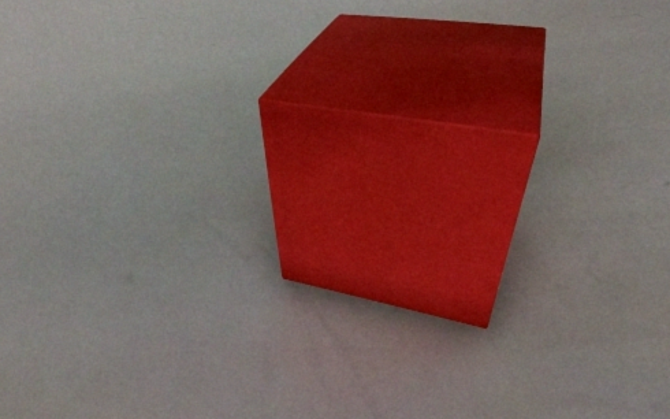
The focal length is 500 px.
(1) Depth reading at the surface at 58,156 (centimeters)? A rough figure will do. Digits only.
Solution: 18
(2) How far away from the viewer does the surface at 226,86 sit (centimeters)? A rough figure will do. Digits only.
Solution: 22
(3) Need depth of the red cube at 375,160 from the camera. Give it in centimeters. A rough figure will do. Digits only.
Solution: 9
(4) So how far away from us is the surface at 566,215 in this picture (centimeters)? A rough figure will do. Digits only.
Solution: 14
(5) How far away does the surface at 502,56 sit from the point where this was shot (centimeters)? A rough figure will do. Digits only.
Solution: 11
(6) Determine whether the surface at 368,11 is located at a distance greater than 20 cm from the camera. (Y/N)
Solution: Y.
